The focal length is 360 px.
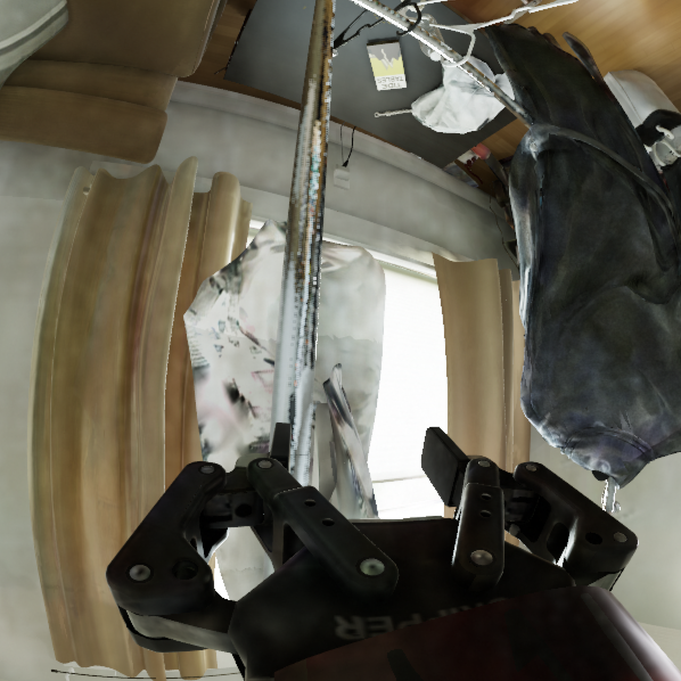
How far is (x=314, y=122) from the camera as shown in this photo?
9.50 inches

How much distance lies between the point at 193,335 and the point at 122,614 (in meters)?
0.20

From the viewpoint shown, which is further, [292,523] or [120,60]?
[120,60]

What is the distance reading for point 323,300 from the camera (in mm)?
264

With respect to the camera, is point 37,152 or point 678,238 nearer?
point 678,238

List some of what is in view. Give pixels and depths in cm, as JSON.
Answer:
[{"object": "clothes rack", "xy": [298, 236], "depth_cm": 22.0}, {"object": "dark hanger", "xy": [403, 5], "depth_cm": 40.7}, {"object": "dark garment", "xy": [622, 346], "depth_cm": 53.3}, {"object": "book", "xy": [386, 72], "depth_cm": 84.2}, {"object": "white hanger", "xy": [465, 29], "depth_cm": 44.0}]

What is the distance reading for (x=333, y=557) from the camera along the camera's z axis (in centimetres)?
6.6

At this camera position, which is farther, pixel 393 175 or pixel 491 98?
pixel 393 175

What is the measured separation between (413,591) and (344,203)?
1594 mm

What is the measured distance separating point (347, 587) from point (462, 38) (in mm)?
1146

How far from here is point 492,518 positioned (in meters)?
0.08

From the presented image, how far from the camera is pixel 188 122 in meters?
1.23

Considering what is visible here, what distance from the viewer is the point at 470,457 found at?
13.6 centimetres

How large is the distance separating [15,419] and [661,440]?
65.73 inches

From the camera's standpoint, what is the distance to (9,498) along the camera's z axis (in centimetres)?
70.4

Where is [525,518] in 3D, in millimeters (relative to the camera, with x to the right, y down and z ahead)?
(71, 67, 111)

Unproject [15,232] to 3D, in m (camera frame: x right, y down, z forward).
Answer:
(-1.129, -0.388, 0.835)

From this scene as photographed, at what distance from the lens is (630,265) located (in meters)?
0.52
